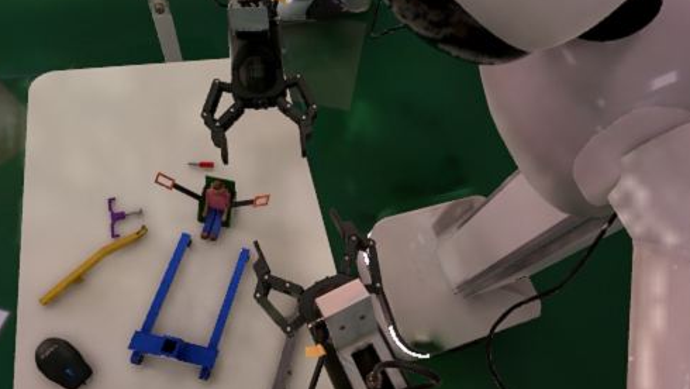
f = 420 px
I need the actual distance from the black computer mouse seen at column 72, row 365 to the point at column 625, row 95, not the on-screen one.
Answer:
894 mm.
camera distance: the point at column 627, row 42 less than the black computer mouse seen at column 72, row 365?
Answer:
Yep.
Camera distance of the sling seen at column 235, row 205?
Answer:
881 mm.
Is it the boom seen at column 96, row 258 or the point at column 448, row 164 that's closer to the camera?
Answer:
The boom seen at column 96, row 258.
